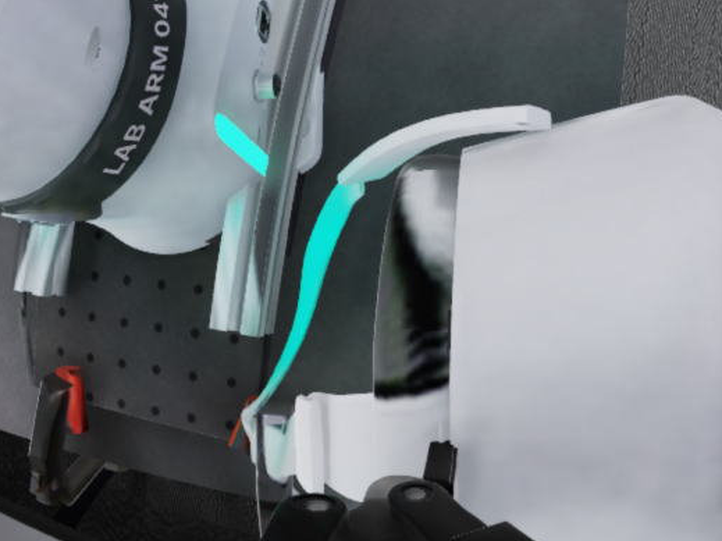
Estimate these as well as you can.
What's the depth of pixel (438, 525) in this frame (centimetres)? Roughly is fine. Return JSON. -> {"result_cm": 10}
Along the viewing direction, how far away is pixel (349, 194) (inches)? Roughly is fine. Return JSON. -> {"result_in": 9}
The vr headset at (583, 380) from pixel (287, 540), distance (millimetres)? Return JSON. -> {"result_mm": 72}
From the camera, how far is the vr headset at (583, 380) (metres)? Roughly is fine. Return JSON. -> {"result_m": 0.13}
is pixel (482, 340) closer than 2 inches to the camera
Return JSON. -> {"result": false}
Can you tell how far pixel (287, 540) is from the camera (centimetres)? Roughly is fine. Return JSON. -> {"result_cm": 10}
